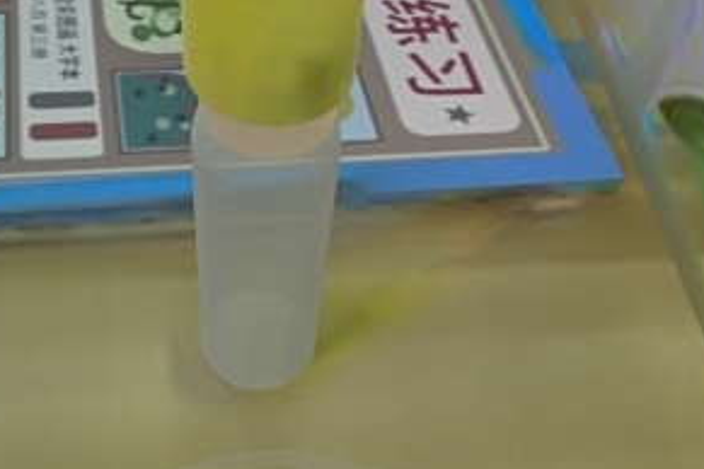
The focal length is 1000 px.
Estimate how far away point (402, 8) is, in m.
0.306
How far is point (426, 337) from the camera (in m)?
0.244
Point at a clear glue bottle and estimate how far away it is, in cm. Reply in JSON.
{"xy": [238, 175], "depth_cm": 17.0}
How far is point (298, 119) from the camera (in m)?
0.157
